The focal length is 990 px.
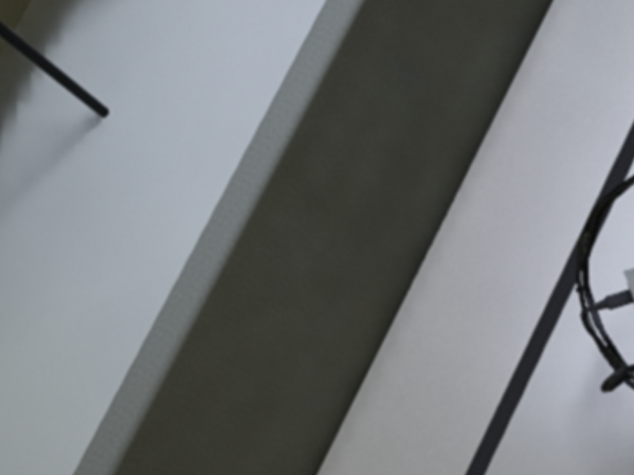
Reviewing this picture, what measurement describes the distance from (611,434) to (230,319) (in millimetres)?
444

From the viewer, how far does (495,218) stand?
45.90 inches

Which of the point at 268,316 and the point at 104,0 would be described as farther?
the point at 104,0

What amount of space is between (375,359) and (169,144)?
44.0 cm

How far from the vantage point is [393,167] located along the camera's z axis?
3.395ft

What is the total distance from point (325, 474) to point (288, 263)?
0.333m

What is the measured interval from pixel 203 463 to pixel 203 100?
2.000 ft

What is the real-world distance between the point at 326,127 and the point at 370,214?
0.541 ft

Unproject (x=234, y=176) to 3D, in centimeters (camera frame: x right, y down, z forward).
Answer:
(-7.0, -5.2, 84.5)

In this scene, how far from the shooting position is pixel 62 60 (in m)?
1.495

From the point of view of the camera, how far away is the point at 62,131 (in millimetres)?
1449

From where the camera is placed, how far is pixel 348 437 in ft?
3.745

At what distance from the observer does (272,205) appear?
85.7 centimetres

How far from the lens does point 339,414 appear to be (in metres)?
1.150

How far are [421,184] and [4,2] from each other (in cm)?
77.8

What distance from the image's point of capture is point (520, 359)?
110.2 cm

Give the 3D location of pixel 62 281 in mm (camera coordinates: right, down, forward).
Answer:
(-350, 61, 1361)

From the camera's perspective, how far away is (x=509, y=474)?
106.3cm

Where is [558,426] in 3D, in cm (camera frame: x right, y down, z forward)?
(26.1, 20.4, 106.1)
